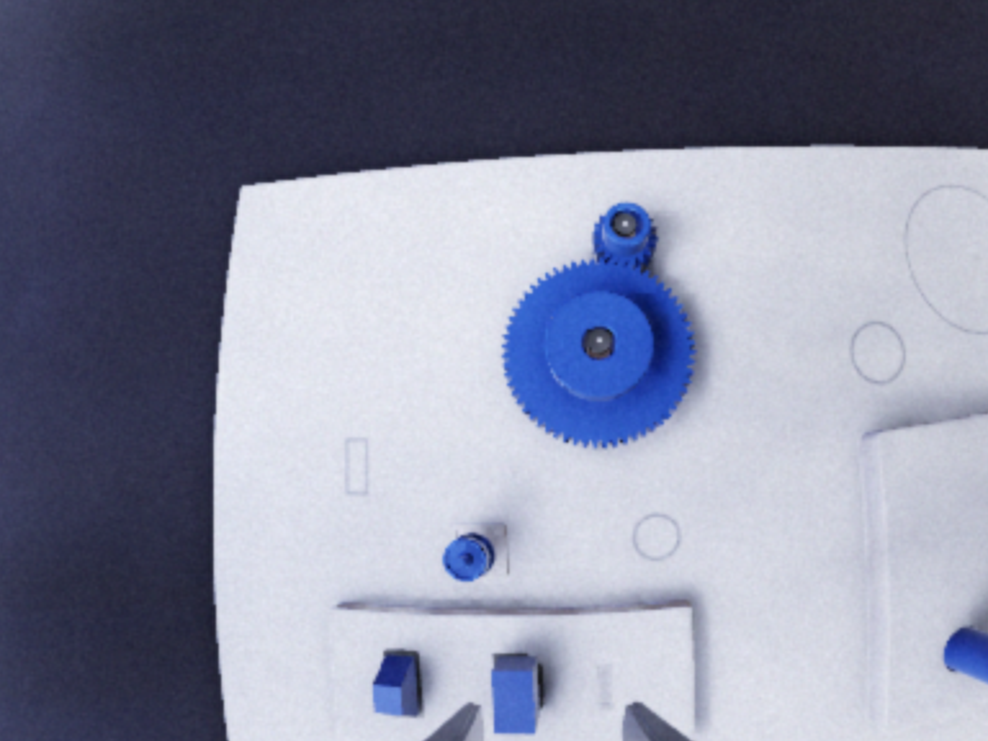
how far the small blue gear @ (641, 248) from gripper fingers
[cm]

About 14.4 cm

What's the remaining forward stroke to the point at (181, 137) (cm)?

About 19.8 cm

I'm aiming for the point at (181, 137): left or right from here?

Left

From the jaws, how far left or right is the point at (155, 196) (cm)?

Left 18.2 cm

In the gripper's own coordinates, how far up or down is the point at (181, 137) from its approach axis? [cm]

Up 9.6 cm

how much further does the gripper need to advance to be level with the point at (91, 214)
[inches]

About 7.0 in

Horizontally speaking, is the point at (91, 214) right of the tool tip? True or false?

False

